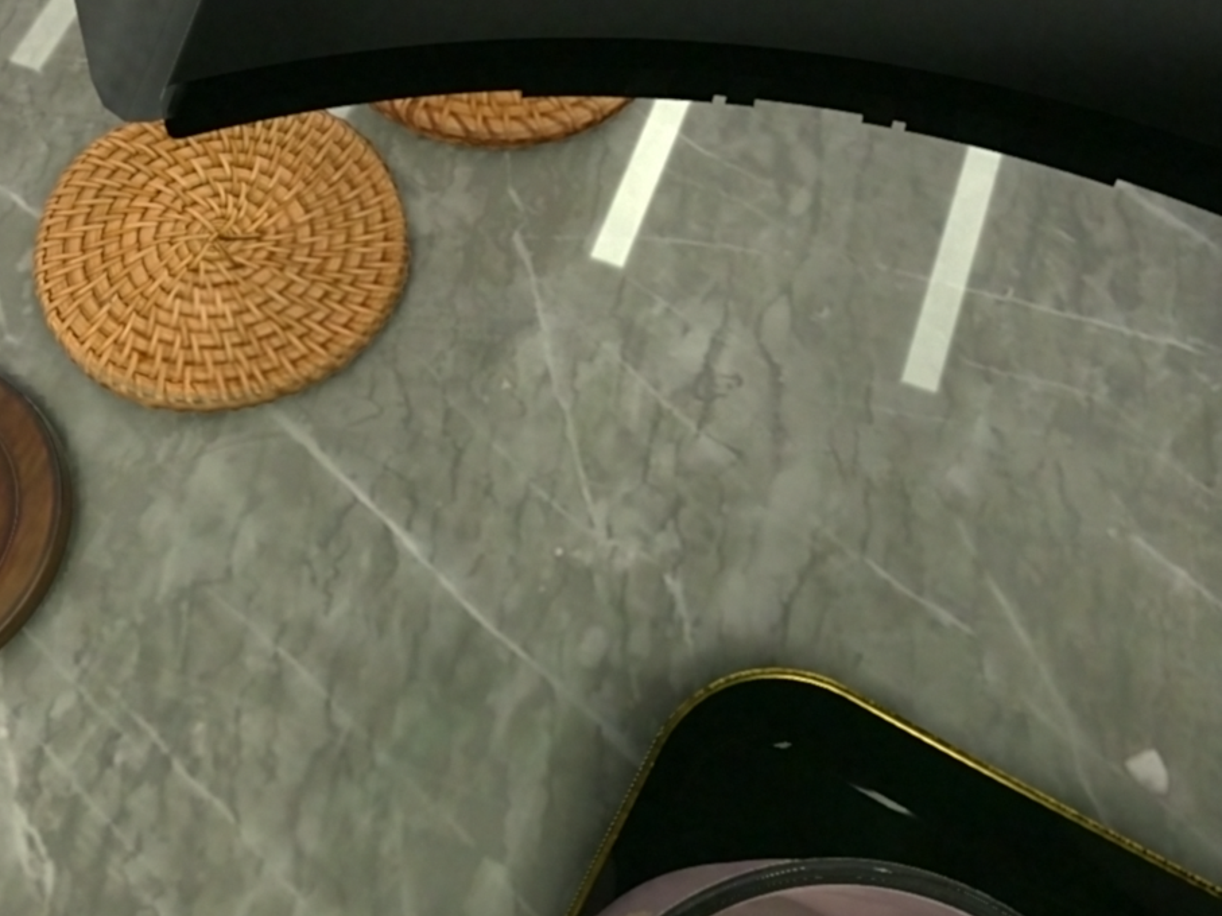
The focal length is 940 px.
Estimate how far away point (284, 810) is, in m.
0.217
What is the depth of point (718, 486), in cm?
24.2
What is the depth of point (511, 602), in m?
0.232
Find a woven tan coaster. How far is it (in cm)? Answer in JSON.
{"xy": [255, 244], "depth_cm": 25.4}
